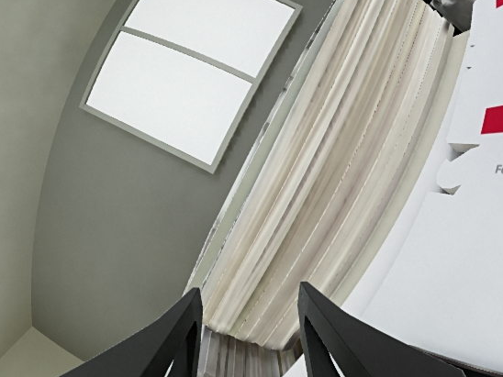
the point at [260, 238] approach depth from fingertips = 8.7 inches
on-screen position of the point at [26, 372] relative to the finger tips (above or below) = below
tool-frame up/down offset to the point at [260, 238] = down: 4.0 inches
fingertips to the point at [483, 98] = 10.5 inches
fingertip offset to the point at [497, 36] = right: 10.4 inches / up: 7.1 inches / forward: 4.6 inches
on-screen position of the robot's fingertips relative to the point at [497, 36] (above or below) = below
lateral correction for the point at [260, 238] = right
